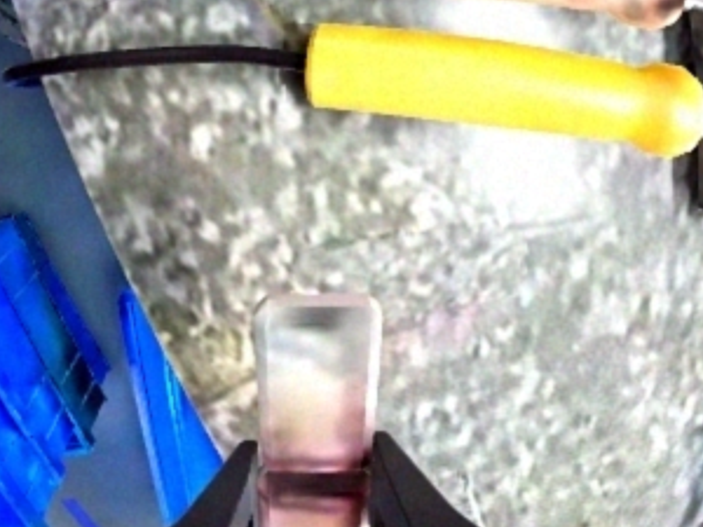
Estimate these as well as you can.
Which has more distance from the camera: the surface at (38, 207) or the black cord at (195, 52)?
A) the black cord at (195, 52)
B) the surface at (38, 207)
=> B)
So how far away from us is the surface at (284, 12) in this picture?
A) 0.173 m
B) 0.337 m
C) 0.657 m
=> A)
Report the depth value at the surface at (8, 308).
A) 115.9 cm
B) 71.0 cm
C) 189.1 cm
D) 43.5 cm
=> B)
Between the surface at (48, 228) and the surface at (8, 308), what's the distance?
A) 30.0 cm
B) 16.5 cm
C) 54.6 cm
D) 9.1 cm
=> A)
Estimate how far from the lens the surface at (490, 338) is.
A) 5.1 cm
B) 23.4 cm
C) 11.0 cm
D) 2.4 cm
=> B)
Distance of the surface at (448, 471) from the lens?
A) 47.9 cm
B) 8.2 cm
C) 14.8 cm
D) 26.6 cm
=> D)
